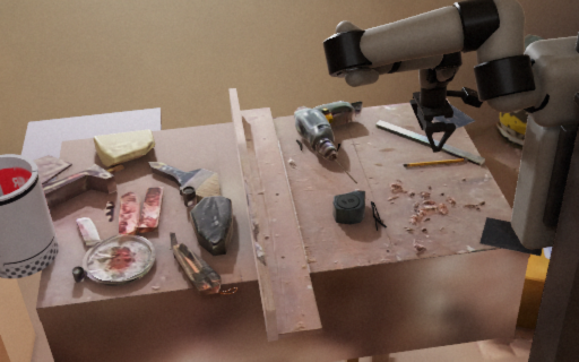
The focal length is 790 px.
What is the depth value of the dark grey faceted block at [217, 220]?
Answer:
1.74 meters.
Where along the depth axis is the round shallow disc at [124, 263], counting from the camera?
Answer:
1.70 meters.
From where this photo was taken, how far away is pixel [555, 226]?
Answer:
1.52 meters.
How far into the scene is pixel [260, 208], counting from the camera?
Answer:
1.81 meters.
